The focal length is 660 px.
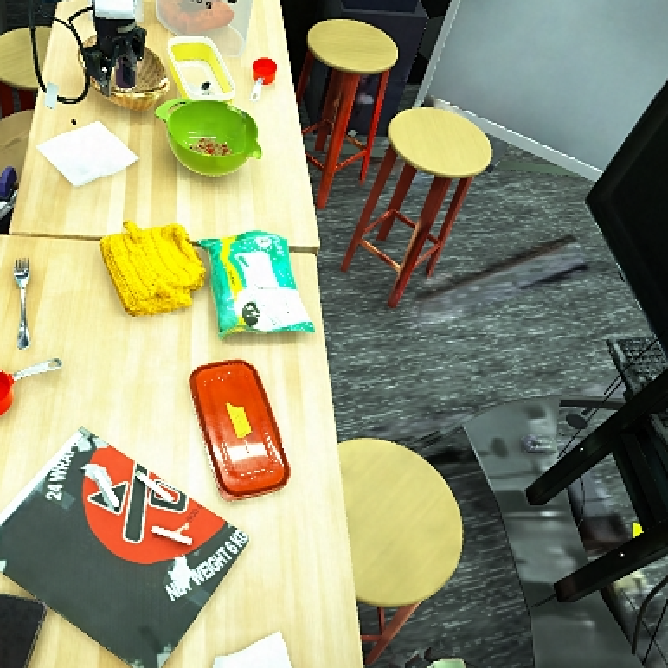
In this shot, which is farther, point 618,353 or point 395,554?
point 618,353

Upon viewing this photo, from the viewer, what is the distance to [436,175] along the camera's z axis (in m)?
2.08

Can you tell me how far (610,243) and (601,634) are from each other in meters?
0.99

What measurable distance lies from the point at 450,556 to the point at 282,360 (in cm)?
53.2

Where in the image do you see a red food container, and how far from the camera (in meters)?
(250, 443), 1.011 meters

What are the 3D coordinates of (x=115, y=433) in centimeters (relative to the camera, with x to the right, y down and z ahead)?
(-33.7, 15.2, 98.4)

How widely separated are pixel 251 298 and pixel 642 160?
1.06 metres

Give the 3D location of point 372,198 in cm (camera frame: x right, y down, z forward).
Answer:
(12.8, -47.4, 232.2)

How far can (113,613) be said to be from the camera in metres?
0.83

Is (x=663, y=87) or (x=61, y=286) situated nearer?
(x=61, y=286)

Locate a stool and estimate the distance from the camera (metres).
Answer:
(436,151), 2.126 metres

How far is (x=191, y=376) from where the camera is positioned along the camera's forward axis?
41.80 inches

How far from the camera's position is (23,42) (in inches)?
80.28

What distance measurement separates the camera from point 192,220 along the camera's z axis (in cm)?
128.9

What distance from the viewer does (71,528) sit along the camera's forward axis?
88.2 centimetres

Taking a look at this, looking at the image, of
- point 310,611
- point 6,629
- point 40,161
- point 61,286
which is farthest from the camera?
point 40,161

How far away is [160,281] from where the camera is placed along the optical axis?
1124 mm

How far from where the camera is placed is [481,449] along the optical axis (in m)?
1.99

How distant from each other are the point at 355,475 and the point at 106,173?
80.4 centimetres
